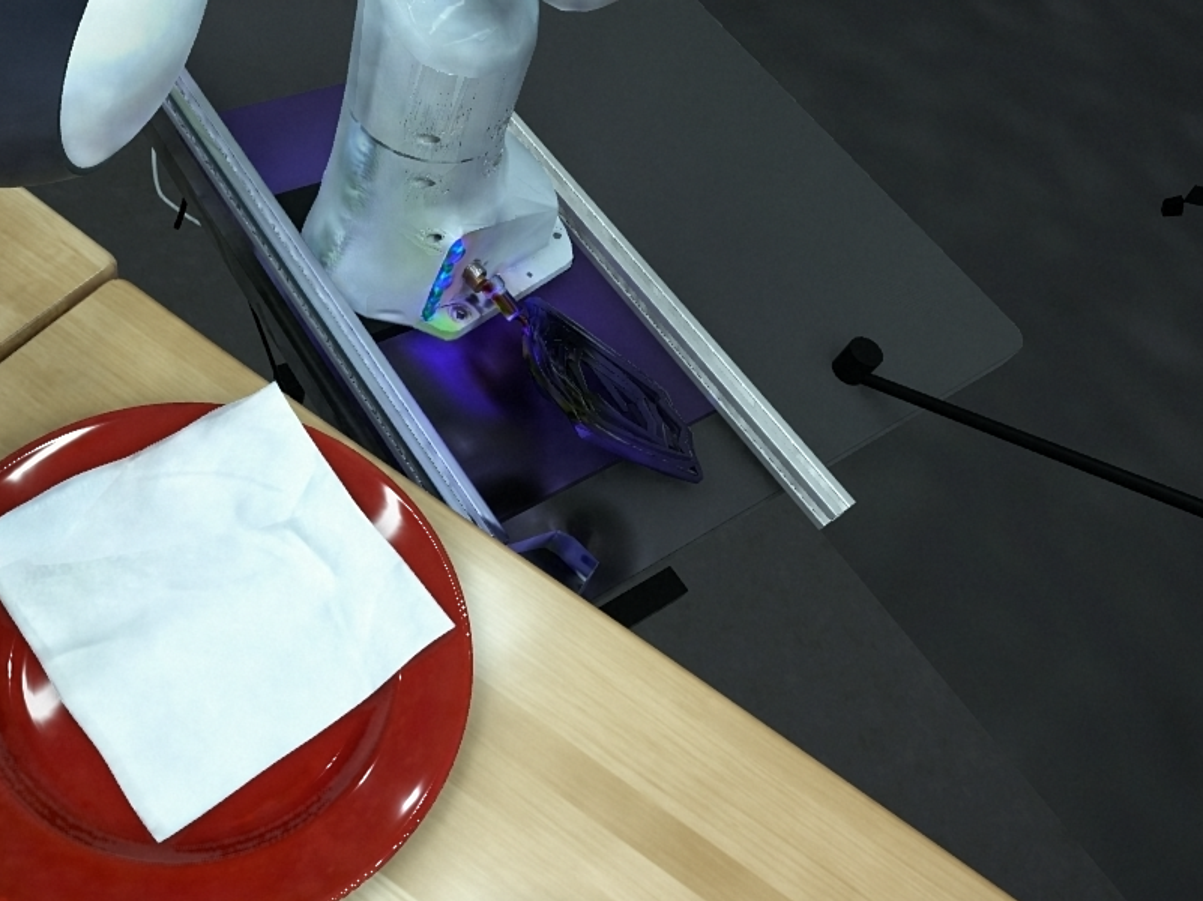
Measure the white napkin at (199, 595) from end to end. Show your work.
Physical size ~ 16.2 cm
Endpoints: (58, 695), (348, 492)
Size in the image = sqrt((348 - 58)**2 + (695 - 492)**2) = 354 px
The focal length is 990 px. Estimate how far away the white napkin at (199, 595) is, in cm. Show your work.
Distance from the camera = focal length * physical size / size in the image = 990 * 16.2 / 354 = 45.3 cm
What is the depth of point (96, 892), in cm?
39.4
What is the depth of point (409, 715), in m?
0.463
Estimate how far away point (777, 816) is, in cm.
50.3
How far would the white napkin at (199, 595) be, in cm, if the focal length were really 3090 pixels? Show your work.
Distance from the camera = focal length * physical size / size in the image = 3090 * 16.2 / 354 = 141.4 cm
